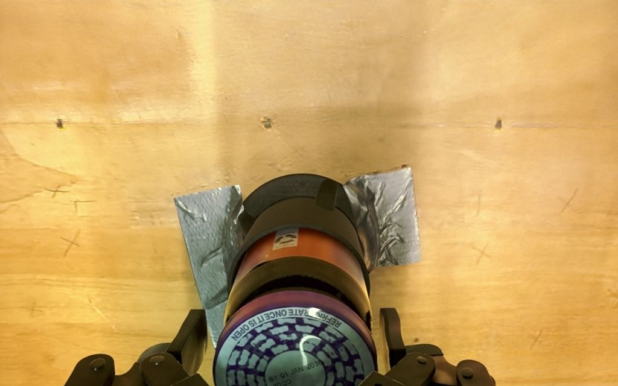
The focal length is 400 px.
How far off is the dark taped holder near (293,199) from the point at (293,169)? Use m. 0.022 m or so.
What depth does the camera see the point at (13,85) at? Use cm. I'd say 26.2 cm.
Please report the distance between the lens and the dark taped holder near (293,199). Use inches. Somewhere near 10.5 in.
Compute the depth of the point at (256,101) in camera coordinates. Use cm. The depth is 26.3 cm.
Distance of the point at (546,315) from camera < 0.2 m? No
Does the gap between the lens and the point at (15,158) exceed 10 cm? Yes
